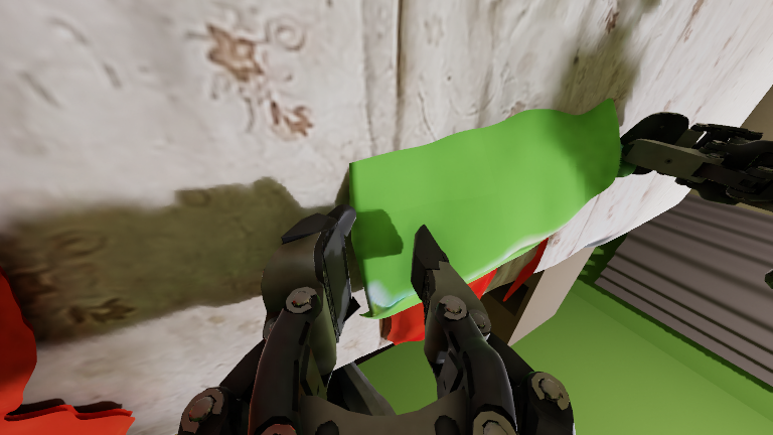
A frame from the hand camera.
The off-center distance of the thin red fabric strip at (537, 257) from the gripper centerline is 20 centimetres to the right.
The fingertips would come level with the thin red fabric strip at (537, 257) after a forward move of 11 centimetres.
